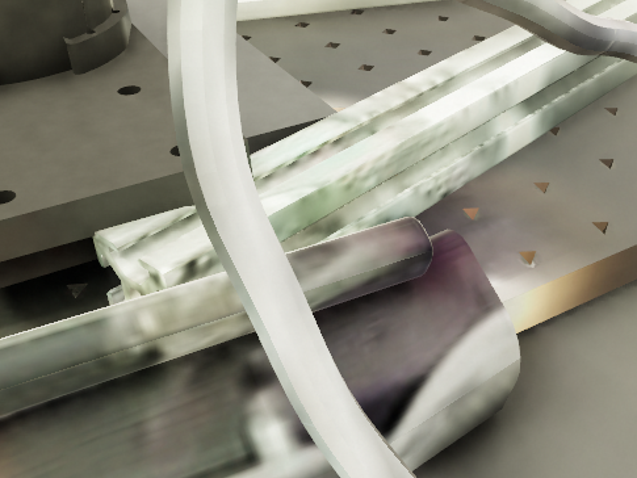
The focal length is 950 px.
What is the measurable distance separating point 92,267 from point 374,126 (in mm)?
82

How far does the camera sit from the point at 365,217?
24.3 cm

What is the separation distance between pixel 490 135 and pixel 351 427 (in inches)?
8.41

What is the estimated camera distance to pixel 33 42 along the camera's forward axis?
0.858 feet

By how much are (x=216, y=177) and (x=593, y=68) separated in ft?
0.89

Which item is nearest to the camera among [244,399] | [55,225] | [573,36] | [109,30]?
[573,36]

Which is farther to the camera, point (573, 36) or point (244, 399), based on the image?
point (244, 399)

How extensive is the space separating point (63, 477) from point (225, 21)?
11.3 cm

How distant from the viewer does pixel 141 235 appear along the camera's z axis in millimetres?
214

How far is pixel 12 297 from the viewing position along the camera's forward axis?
24.1 cm

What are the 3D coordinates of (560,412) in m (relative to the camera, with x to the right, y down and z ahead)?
(0.055, 0.040, 0.211)

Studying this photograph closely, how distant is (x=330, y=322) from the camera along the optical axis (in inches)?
7.42

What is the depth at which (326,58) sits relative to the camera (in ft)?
1.16

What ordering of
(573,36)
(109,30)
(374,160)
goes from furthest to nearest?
(109,30) > (374,160) > (573,36)

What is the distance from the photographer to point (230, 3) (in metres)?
0.07

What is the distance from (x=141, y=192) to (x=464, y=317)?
0.08 meters

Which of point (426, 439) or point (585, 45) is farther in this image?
point (426, 439)

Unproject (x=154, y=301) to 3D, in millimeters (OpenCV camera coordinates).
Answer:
(-27, 11, 166)

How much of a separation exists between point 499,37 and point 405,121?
0.07m

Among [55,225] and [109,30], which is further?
[109,30]

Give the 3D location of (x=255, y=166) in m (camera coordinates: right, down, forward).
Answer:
(-0.015, -0.018, 0.235)

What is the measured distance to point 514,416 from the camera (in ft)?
0.69

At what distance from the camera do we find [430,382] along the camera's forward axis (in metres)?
0.19
